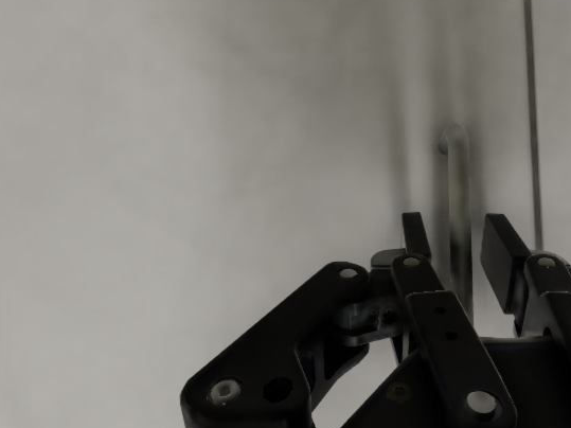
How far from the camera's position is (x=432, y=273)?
0.380 feet

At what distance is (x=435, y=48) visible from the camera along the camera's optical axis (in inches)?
7.62

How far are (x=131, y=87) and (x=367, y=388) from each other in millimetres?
164

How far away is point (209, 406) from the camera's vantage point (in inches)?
3.33

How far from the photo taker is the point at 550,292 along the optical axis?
95mm

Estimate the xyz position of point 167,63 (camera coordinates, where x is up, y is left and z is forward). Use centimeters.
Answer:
(6.6, 4.7, 21.6)

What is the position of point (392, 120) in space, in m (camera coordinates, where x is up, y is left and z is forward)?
(0.041, -0.049, 0.192)

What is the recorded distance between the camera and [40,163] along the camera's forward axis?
218mm

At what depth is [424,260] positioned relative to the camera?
0.404ft

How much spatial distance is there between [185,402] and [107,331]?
12.6 centimetres

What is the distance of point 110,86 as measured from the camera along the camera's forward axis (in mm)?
219

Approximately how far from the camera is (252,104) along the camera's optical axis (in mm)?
205

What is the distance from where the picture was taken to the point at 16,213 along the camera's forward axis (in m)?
0.217

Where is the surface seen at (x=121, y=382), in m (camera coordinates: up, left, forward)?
(-0.068, 0.061, 0.196)
